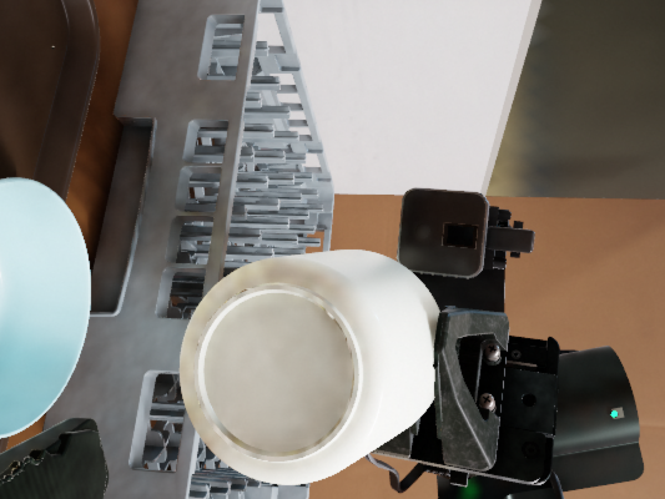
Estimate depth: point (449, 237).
Roughly 12.2 in
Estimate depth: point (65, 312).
Roughly 13.3 in
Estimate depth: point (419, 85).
Roughly 31.6 in
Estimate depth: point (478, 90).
Roughly 31.6 in
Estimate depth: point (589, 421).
Roughly 12.7 in
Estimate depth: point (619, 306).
Roughly 39.5 in
